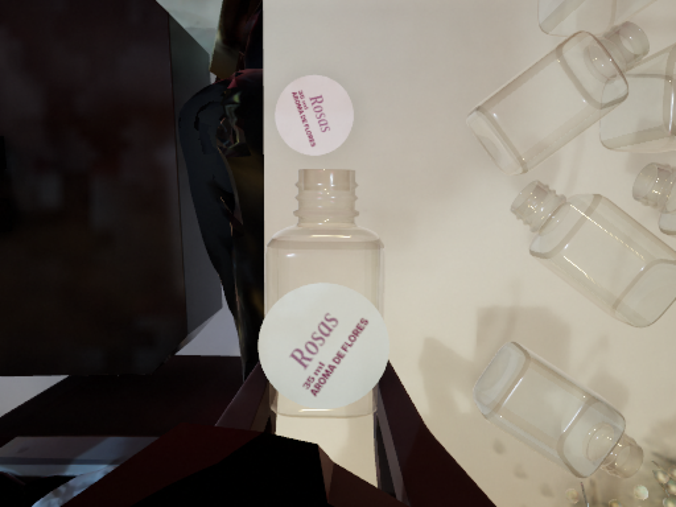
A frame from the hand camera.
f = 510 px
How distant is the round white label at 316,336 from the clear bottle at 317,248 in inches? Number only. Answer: 0.8
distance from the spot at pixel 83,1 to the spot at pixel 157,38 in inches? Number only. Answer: 4.7
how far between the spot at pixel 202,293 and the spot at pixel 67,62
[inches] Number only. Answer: 16.1
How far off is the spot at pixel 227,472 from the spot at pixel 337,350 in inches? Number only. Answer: 3.8
